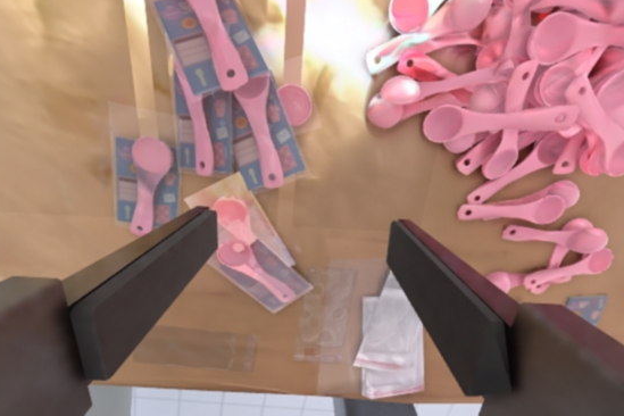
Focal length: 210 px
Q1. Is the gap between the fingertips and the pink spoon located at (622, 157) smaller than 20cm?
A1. Nope

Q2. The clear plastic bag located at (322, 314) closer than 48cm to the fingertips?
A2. Yep

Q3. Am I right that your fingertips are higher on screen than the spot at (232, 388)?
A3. Yep

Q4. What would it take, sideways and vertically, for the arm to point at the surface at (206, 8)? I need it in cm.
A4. Left: 7.5cm, up: 12.5cm

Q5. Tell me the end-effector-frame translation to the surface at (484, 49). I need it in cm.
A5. Right: 16.4cm, up: 11.0cm, forward: 15.1cm

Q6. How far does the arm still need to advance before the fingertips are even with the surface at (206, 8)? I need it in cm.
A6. About 12.0cm

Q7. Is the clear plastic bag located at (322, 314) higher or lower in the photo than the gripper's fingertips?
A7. Lower

